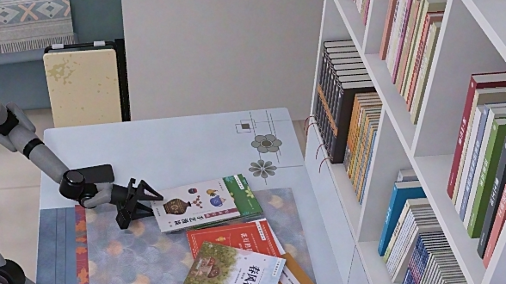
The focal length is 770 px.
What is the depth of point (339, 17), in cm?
199.0
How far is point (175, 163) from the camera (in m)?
2.357
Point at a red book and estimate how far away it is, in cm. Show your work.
Location: (248, 234)
Edge pixels: (188, 241), (273, 239)
Size in pixels = √((273 - 188)² + (241 - 239)²) = 85 px
Physical size ≈ 23.2 cm
Distance = focal length · physical size / size in pixels = 770 · 23.2 / 85 = 210.2 cm
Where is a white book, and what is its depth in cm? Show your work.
Location: (213, 200)
Edge pixels: (154, 213), (231, 196)
Size in pixels = √((231 - 154)² + (213 - 196)²) = 79 px
Physical size ≈ 22.9 cm
Distance = focal length · physical size / size in pixels = 770 · 22.9 / 79 = 223.2 cm
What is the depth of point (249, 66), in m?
3.471
